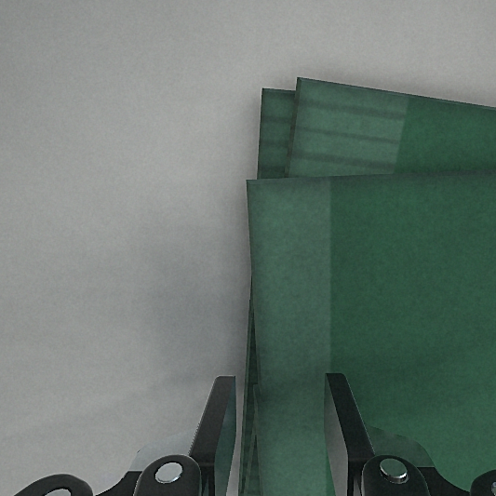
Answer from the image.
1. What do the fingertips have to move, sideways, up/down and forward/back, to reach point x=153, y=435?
1.9 in left; 1.0 in down; 0.8 in forward
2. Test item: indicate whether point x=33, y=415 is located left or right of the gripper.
left
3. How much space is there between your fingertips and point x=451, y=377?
2.3 in
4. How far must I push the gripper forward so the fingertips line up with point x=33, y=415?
0.6 in
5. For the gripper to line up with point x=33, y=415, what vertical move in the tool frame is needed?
0.6 in down
